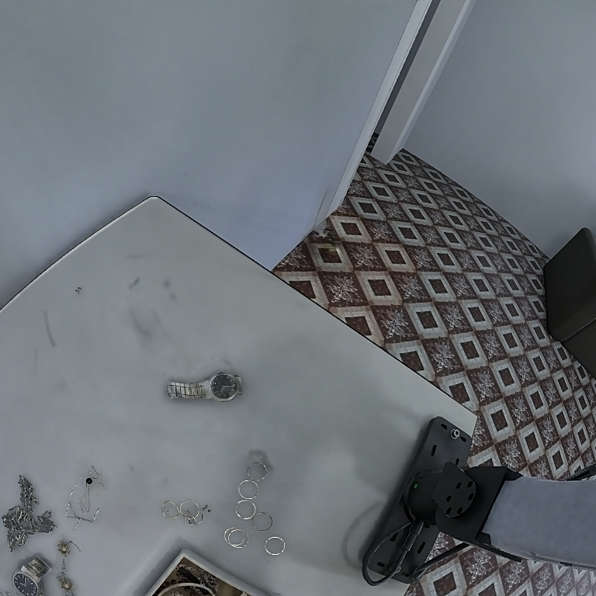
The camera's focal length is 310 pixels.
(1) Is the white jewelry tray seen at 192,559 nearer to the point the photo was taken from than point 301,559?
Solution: yep
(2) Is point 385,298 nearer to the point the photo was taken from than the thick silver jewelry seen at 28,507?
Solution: nope
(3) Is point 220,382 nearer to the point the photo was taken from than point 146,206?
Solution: yep
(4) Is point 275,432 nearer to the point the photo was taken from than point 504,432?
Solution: yep
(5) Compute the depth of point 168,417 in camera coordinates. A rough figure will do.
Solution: 28 cm
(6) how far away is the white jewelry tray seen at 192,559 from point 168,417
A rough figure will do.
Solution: 14 cm
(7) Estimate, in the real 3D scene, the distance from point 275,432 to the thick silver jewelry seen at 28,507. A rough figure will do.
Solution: 29 cm
